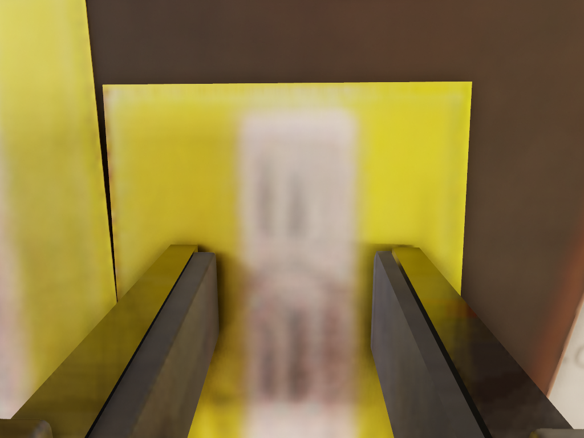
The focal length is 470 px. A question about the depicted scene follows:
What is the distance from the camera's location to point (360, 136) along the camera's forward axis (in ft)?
0.23

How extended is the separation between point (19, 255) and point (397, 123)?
62mm

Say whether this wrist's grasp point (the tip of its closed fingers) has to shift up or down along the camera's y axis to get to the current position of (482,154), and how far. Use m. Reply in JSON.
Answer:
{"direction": "up", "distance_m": 0.021}

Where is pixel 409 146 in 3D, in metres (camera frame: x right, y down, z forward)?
(0.018, -0.011, 0.070)

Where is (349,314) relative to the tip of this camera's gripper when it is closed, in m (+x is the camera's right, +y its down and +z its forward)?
(0.009, 0.003, 0.001)

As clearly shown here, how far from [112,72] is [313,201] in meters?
0.04

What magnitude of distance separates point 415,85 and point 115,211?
4.9 cm

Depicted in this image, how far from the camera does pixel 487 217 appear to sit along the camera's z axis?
7.3 cm

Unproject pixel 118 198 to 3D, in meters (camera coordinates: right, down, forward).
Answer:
(-0.027, -0.003, 0.072)

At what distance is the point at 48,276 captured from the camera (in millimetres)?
74

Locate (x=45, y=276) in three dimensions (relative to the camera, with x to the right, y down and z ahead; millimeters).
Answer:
(-39, 9, 74)

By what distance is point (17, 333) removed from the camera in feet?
0.25

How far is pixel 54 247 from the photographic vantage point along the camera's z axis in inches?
2.88

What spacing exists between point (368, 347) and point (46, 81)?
64 mm

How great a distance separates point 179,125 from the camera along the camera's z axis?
7.0cm

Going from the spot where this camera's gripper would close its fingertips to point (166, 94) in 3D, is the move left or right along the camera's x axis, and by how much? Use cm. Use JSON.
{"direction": "left", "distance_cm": 1.9}

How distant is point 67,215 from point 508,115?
0.07m

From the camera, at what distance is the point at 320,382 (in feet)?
0.25

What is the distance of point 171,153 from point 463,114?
4.4 centimetres

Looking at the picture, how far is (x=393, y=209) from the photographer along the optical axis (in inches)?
2.82

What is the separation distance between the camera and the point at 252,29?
0.07 meters

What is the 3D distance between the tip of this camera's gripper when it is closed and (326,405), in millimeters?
20
